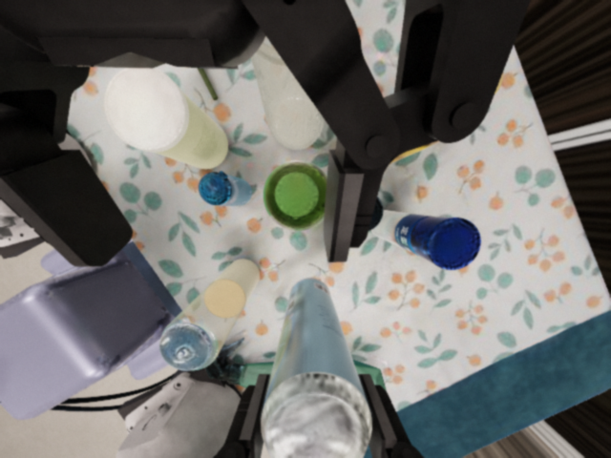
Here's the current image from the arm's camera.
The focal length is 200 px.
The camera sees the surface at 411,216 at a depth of 237 mm.
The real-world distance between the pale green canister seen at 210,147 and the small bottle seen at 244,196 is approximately 78 mm.
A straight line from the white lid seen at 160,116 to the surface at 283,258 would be 247 mm long.
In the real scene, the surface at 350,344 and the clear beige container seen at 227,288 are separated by 268 mm, point to point.
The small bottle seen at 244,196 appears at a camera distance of 296 mm.
